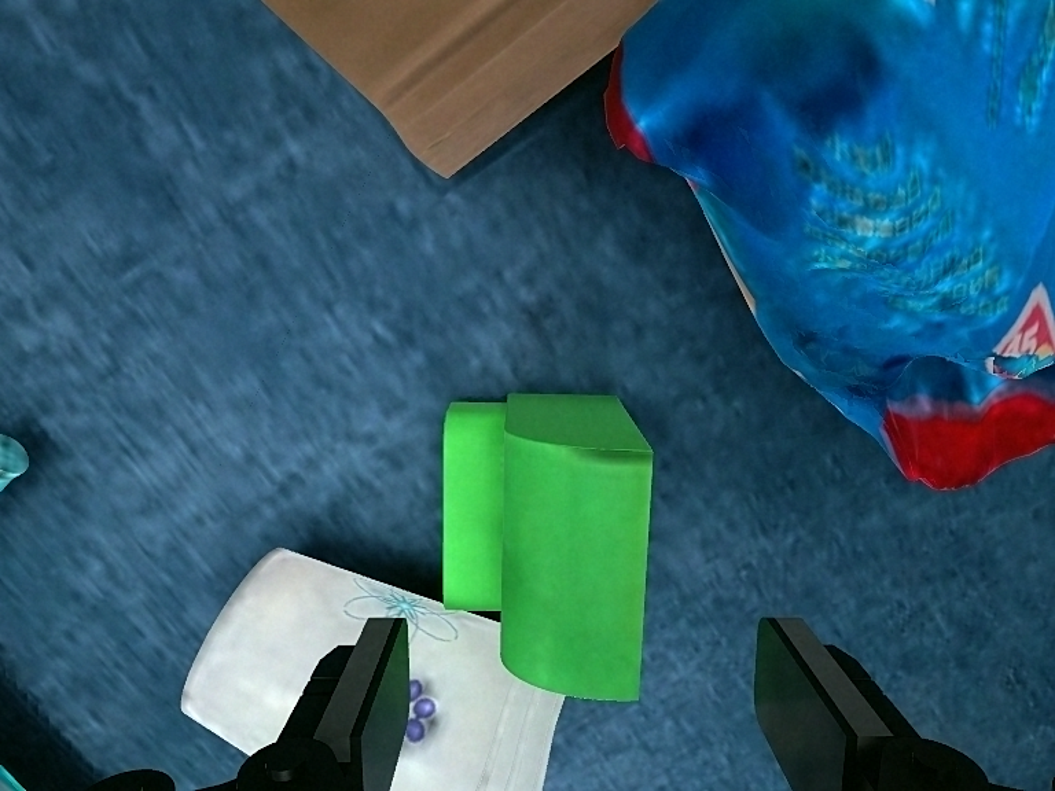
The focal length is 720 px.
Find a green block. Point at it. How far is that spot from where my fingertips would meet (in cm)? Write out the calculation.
Where the fingertips would meet: at (582, 662), depth ≈ 13.8 cm
Green block: at (510, 529), depth ≈ 17.9 cm
Ahead = object depth − fingertip depth = 17.9 − 13.8 = 4.1 cm
Right of the fingertips ≈ -1.5 cm
Down from the fingertips ≈ -1.8 cm
Total distance = √(ahead² + right² + down²) = √(4.1² + (-1.5)² + (-1.8)²) = 4.7 cm
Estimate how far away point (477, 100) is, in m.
0.15
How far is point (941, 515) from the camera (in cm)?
23.5
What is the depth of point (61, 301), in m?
0.22
